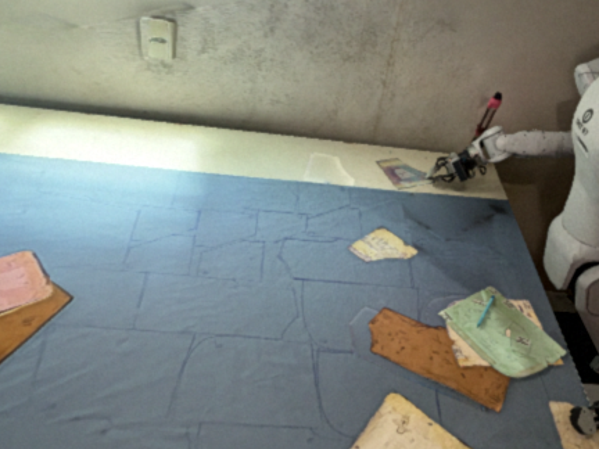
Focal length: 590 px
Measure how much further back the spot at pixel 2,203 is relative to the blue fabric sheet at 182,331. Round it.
0.3m
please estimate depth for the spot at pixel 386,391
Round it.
1.3m
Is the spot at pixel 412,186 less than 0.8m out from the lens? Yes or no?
no
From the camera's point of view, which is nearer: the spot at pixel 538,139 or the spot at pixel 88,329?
the spot at pixel 88,329
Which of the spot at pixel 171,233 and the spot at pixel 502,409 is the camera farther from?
the spot at pixel 171,233
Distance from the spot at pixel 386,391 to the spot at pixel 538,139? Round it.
1.0m
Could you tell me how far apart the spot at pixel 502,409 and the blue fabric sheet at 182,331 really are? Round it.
0.7m
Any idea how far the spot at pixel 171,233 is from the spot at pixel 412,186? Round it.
0.8m
